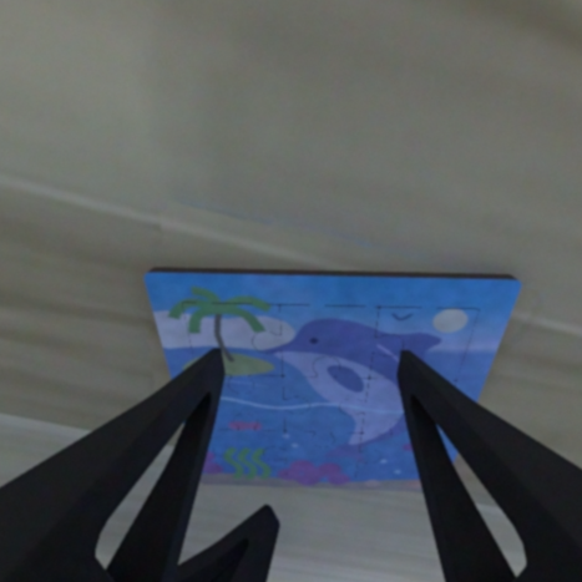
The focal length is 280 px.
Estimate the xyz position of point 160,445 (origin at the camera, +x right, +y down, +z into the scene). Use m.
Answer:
(-0.029, 0.037, 0.072)

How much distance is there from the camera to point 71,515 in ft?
0.162

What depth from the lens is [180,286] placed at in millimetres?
116

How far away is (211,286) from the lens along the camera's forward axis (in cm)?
11.4

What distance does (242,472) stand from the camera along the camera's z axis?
17.9 centimetres

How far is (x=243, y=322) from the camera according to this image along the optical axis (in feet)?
0.400

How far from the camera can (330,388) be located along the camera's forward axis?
138mm

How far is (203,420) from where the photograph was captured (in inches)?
3.88

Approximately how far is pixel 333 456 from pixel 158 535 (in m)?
0.105

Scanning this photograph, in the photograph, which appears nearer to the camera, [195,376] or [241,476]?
[195,376]

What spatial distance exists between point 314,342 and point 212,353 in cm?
4.3

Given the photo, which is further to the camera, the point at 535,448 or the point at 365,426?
the point at 365,426

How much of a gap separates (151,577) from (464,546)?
7.8 cm

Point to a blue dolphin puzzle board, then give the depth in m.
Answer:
[167, 293], 0.118 m

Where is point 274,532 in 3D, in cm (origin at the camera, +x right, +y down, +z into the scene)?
(-0.5, 12.2, 15.5)

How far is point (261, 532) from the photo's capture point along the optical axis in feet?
0.513

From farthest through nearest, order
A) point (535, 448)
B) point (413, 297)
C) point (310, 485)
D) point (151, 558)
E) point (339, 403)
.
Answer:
point (310, 485)
point (339, 403)
point (413, 297)
point (151, 558)
point (535, 448)
